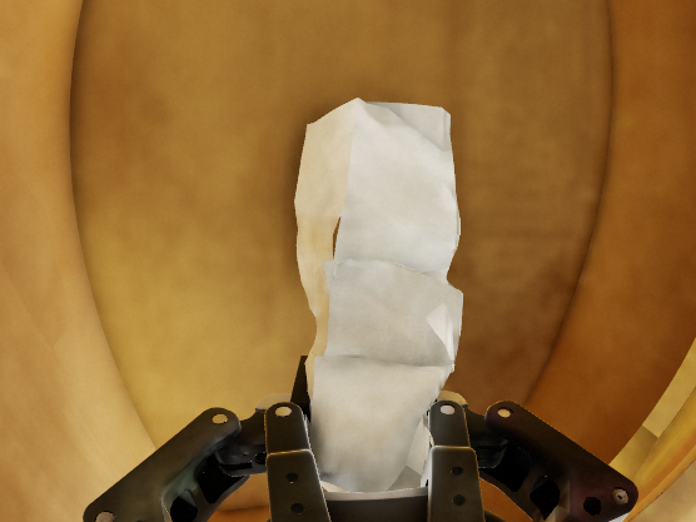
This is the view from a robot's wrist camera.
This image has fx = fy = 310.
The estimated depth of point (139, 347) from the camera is 13.7 cm.
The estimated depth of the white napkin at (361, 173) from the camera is 8.7 cm.
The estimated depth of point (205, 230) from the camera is 13.1 cm.
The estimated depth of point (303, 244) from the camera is 11.7 cm.
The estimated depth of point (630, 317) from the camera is 21.7 cm.
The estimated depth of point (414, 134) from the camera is 9.9 cm.
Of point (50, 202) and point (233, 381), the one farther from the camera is point (233, 381).
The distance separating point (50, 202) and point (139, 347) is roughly 9.1 cm.
